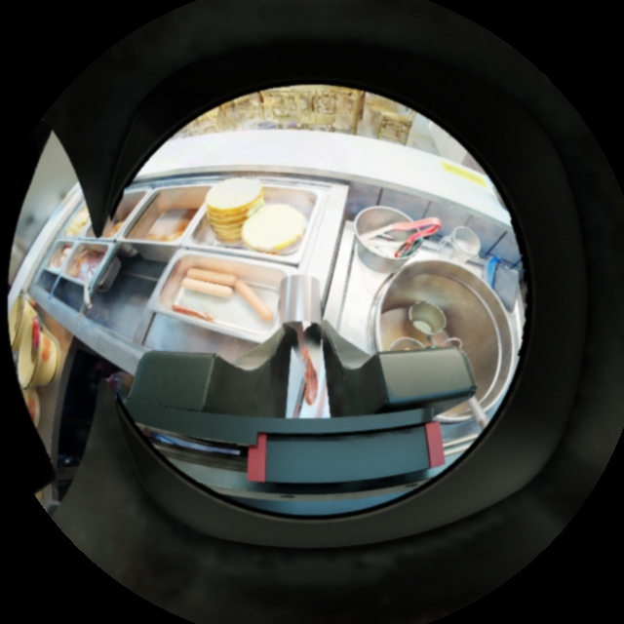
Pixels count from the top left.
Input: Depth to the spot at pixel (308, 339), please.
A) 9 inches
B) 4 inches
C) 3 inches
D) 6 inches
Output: B)
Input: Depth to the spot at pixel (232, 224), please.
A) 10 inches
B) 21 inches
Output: B)
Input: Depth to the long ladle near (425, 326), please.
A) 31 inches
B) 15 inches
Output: A)
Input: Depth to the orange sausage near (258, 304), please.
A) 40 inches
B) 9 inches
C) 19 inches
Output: C)
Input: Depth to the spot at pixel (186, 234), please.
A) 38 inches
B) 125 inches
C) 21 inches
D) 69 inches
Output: C)
